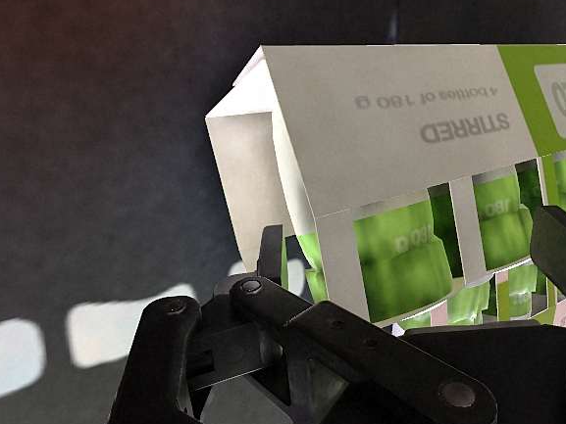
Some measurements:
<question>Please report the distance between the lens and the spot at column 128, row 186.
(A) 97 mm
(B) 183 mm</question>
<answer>(B) 183 mm</answer>
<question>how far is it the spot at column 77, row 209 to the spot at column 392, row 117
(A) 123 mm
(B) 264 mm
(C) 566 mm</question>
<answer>(A) 123 mm</answer>
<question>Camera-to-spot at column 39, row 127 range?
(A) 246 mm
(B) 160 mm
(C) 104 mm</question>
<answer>(B) 160 mm</answer>
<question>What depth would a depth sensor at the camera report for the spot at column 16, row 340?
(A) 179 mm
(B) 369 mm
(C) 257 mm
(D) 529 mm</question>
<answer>(A) 179 mm</answer>
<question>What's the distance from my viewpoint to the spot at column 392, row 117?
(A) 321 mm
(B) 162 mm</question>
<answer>(B) 162 mm</answer>
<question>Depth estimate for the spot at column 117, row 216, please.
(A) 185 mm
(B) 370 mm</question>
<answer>(A) 185 mm</answer>
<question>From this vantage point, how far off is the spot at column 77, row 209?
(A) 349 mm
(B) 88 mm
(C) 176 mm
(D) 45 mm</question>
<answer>(C) 176 mm</answer>
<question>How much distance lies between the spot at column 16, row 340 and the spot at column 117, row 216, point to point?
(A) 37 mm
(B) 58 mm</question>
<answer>(B) 58 mm</answer>
